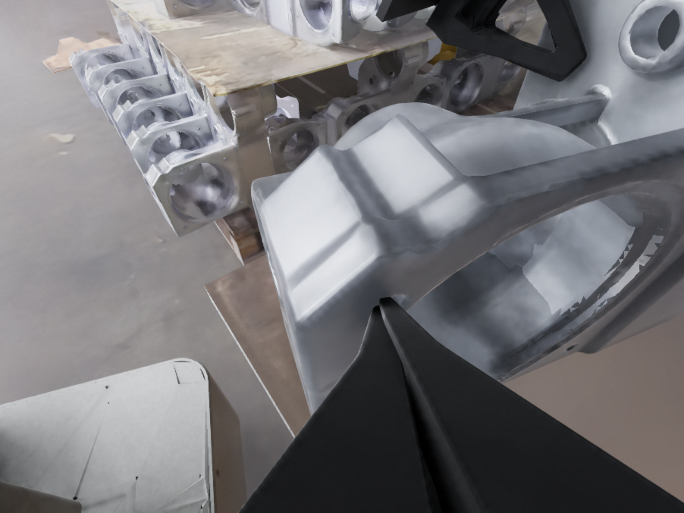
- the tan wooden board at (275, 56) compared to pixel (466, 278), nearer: pixel (466, 278)
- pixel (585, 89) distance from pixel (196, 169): 89.2 cm
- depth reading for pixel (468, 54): 124.7 cm
